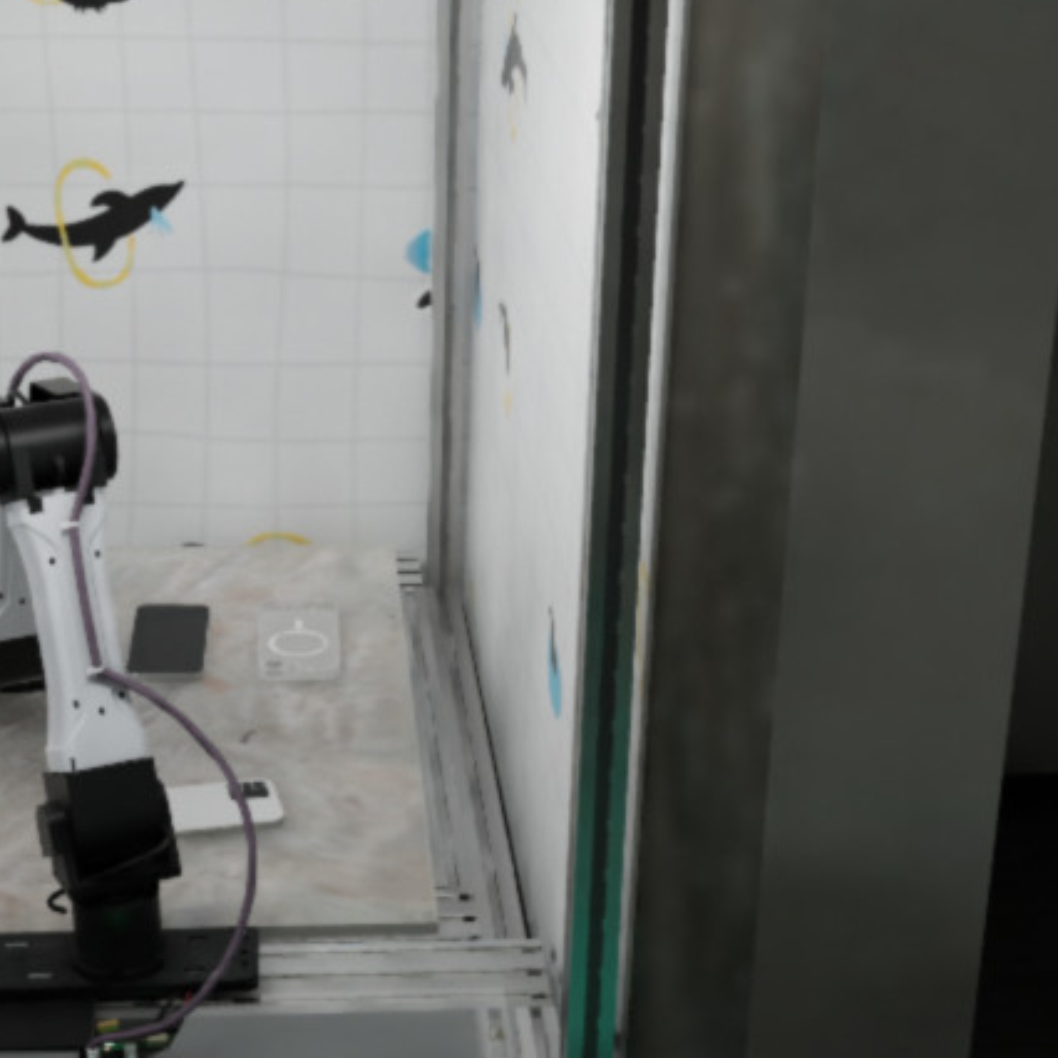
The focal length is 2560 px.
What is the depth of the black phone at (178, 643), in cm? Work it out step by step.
Physical size ≈ 7.2 cm
Endpoints: (129, 643), (207, 643)
Apparent size = 207 − 129 = 78 px
Depth = focal length × physical size / apparent size = 2560 × 7.2 / 78 = 236.3 cm
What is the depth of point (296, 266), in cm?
249.6
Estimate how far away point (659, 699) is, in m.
2.63
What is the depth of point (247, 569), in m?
2.51
